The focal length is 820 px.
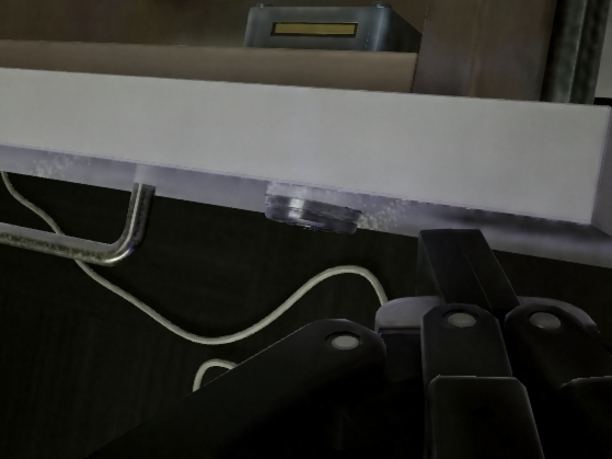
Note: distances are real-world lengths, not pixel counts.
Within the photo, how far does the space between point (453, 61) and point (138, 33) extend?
190 mm

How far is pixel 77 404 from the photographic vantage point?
1266 millimetres

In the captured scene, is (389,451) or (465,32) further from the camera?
(465,32)

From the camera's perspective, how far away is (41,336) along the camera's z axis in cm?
132.2

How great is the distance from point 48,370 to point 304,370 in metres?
1.279

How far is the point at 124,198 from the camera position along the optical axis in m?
1.266

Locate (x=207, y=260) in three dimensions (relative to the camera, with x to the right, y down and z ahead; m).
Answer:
(-0.141, 0.044, 1.172)

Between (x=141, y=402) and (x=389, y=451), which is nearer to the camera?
(x=389, y=451)

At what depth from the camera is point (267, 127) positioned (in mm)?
157

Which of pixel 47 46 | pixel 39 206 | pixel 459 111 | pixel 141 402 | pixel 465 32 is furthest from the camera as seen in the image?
pixel 39 206

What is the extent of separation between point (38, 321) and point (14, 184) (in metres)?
0.244

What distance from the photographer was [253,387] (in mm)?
107

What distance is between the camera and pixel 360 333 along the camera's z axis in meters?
0.120

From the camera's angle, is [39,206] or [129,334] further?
[39,206]

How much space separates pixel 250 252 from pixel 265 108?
0.983 m

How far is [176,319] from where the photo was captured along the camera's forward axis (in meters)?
1.188

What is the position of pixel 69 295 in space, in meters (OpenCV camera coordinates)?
(-0.376, 0.104, 1.301)

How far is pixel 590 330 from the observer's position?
0.441 feet

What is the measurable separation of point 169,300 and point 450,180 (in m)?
1.090

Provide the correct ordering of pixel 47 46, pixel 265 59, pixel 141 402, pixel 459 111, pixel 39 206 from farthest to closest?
pixel 39 206
pixel 141 402
pixel 47 46
pixel 265 59
pixel 459 111

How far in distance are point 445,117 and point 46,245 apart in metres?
0.191

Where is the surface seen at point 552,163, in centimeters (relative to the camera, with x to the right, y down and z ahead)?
(3.9, -1.0, 12.9)

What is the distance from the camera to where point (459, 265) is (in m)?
0.149
